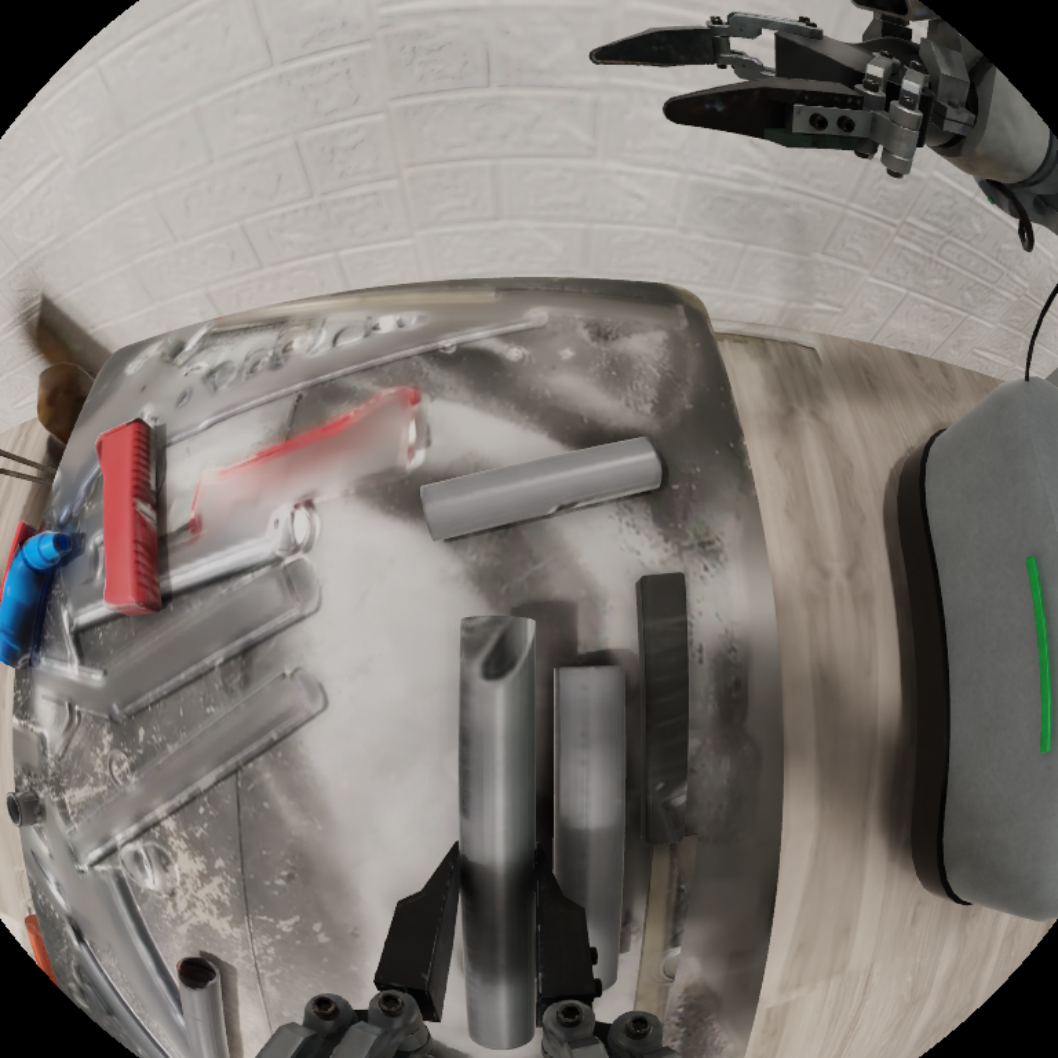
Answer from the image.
Along its longest axis, how long is the short gray pipe at (537,496)? Reply in plain English.
Answer:
The maximum extent of the short gray pipe at (537,496) is roughly 0.091 meters.
distance from camera to the gray pipe at (489,976)? Reply in plain English.
Answer:
The gray pipe at (489,976) sits 0.087 meters from the camera.
For my lab report, what is the width of the short gray pipe at (537,496)? Reply in plain English.
Answer:
The span of the short gray pipe at (537,496) from edge to edge is 0.021 meters.
What distance is there between the short gray pipe at (537,496) and the blue pipe fitting at (37,561)? Reply in plain English.
Answer:
The estimated distance from the blue pipe fitting at (37,561) to the short gray pipe at (537,496) is 0.296 meters.
